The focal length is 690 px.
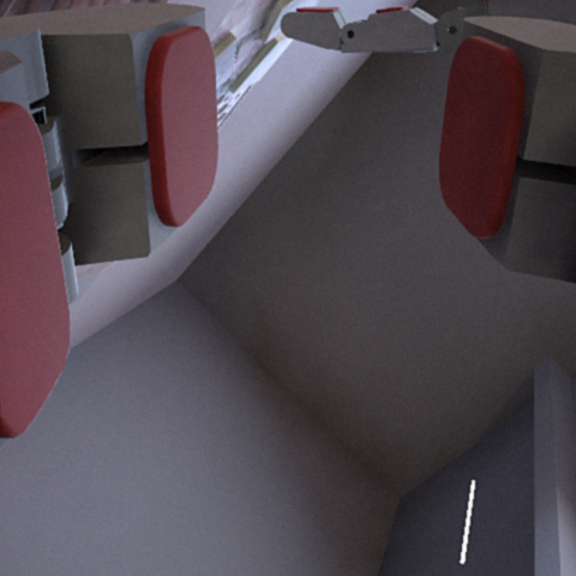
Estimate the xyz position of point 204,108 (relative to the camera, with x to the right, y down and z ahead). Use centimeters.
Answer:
(-1.5, -3.2, 12.7)

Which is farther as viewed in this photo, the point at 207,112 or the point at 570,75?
the point at 207,112

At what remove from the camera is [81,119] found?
102 mm

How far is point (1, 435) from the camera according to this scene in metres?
0.067

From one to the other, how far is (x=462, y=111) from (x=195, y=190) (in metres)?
0.050

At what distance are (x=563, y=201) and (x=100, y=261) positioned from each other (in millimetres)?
73

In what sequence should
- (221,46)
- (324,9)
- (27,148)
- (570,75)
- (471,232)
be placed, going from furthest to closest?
(221,46), (324,9), (471,232), (570,75), (27,148)

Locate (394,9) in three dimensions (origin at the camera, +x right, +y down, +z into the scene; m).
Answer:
(0.079, -0.207, 0.523)

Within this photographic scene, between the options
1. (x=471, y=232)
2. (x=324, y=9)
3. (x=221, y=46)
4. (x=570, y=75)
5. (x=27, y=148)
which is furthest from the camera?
(x=221, y=46)

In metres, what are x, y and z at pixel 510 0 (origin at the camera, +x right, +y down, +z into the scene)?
(0.156, -0.201, 0.488)

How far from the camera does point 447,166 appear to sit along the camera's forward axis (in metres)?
0.132

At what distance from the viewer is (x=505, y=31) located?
0.115 m

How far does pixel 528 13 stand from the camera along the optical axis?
487mm

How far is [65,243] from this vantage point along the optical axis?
103 mm

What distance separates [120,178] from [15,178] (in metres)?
0.041

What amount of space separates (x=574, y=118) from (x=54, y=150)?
0.073 meters

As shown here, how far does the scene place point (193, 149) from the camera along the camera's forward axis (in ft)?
0.405

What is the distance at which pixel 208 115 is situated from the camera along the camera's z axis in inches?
5.12

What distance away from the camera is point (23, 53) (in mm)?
85

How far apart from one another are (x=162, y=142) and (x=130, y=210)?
12 millimetres

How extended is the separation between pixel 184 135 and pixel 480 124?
4.9 cm

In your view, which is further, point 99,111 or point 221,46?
point 221,46
